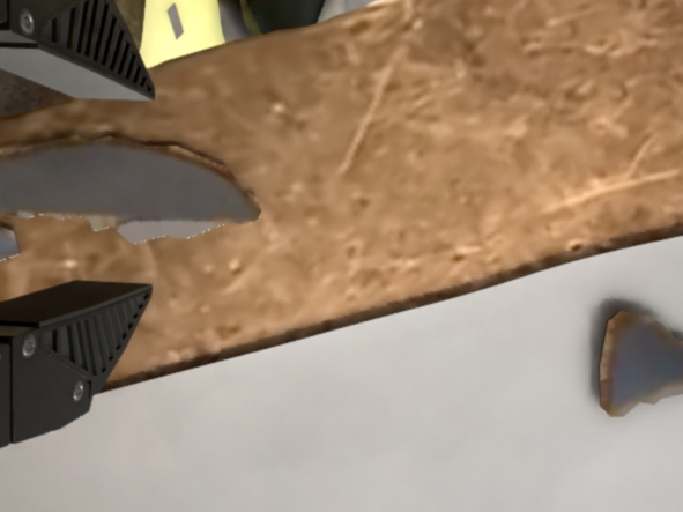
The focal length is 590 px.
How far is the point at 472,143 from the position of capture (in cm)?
22.8

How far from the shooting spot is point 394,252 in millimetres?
231

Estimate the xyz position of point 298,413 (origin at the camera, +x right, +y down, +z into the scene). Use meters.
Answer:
(-0.017, 0.063, 0.233)

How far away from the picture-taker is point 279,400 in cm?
23.3

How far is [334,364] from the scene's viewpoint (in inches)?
9.14

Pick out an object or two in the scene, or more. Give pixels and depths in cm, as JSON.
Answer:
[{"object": "dark crescent scrap", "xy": [184, 202], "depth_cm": 22.6}, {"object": "small dark scrap", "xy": [635, 340], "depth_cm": 23.0}]

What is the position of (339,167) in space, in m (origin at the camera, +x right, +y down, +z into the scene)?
(-0.001, -0.035, 0.228)

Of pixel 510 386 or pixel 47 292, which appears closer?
pixel 47 292

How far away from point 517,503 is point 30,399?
18.8cm

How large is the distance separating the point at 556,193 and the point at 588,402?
8.5 cm

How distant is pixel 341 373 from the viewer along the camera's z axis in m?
0.232

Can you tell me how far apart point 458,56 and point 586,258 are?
9.3 cm

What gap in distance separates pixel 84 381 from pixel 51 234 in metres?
0.091

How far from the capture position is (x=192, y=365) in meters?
0.233

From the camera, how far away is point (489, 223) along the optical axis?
231mm

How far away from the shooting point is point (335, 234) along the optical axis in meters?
0.230

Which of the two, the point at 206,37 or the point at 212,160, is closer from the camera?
the point at 212,160
